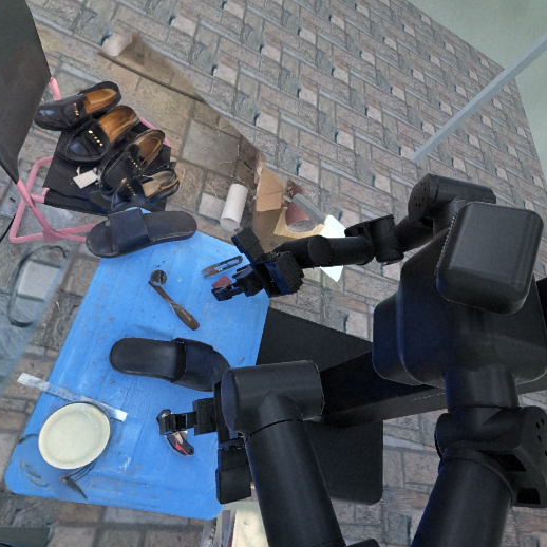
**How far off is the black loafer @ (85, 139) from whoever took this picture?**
127.1 cm

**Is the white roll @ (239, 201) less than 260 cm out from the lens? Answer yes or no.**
Yes

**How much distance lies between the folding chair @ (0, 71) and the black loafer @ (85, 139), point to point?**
29.5 cm

